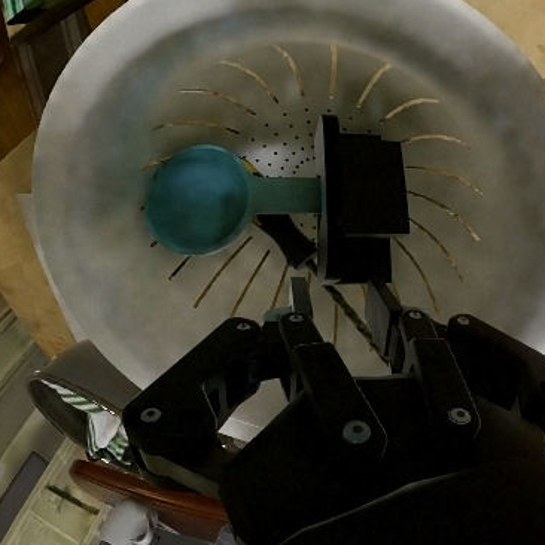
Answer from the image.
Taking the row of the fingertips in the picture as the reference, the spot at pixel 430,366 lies below it.
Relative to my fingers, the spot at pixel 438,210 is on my right.
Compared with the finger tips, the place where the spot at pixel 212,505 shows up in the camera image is lower.
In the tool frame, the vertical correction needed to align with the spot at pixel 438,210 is 29 millimetres up.
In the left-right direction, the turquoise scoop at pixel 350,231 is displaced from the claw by 9 millimetres right.
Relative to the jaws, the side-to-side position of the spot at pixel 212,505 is 115 millimetres left.
